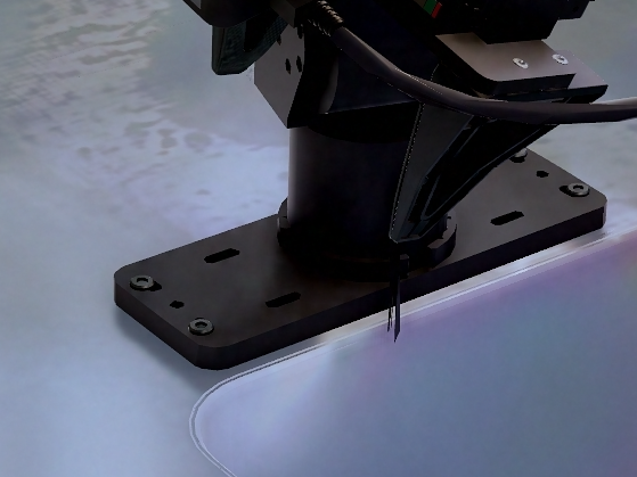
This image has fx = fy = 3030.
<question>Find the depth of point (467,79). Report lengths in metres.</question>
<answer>0.929 m</answer>
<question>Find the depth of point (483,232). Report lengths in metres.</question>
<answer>1.189 m</answer>
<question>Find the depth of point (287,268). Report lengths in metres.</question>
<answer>1.162 m</answer>
